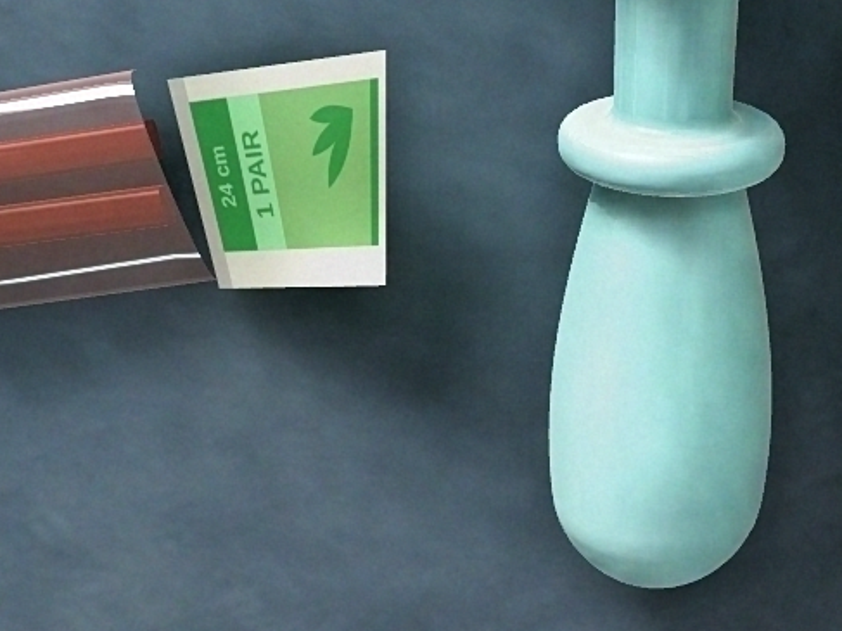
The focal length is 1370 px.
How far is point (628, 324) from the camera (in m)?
0.175
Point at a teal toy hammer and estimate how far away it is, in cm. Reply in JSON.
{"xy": [685, 282], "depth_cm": 17.2}
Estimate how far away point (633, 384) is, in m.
0.177
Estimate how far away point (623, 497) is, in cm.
18.5
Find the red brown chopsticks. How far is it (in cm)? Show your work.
Pixel: (21, 206)
Edge pixels: (50, 83), (69, 298)
Size in the image = √((69 - 50)² + (298 - 83)²) = 216 px
True size ≈ 3.0 cm
Depth = focal length × true size / size in the image = 1370 × 3.0 / 216 = 19.0 cm
